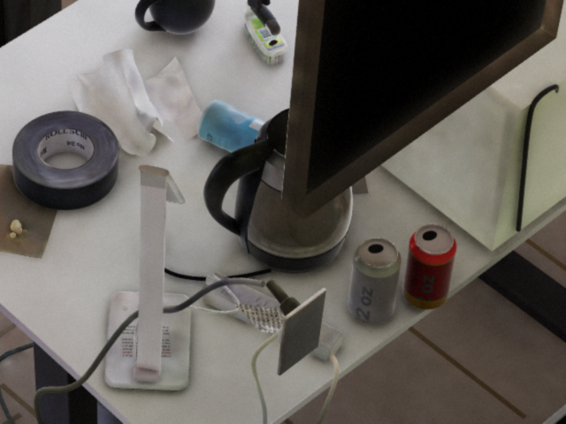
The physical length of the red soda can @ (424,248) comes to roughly 13 cm.
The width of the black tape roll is 15 cm.
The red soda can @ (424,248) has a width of 7 cm.
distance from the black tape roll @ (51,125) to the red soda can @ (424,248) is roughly 60 cm
